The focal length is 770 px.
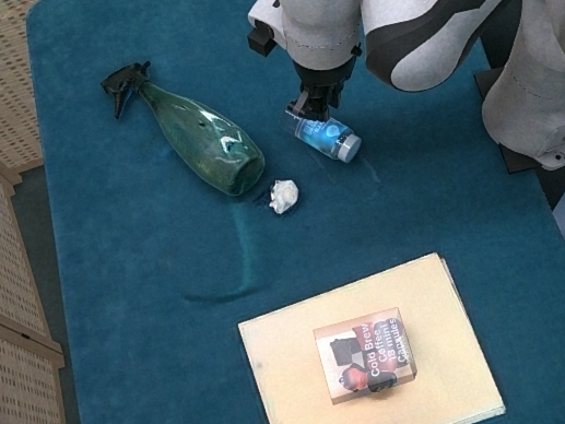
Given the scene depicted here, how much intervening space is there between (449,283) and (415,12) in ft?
1.49

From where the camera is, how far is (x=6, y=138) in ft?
6.04

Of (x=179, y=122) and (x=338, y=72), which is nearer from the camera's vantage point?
(x=338, y=72)

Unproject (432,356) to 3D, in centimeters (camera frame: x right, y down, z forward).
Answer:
(19.9, 19.2, 102.0)

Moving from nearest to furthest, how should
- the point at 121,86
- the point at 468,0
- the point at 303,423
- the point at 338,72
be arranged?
the point at 468,0 → the point at 338,72 → the point at 303,423 → the point at 121,86

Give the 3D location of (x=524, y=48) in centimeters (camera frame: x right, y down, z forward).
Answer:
(29.7, -20.1, 94.6)

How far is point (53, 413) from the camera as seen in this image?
1683mm

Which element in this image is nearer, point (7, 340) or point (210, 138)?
point (210, 138)

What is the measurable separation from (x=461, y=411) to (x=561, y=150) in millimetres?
401

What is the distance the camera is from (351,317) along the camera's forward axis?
3.446ft

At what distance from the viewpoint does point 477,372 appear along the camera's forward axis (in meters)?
1.01

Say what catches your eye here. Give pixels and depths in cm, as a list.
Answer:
- green bottle (226, 153): 107.8 cm
- clear box (346, 367): 96.0 cm

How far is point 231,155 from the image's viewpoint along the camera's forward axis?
1077 mm

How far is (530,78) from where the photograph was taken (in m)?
0.97

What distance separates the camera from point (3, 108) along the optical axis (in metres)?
1.74

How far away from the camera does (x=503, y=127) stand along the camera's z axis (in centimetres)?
109.9

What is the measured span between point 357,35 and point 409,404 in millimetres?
477

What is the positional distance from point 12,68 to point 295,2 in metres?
1.04
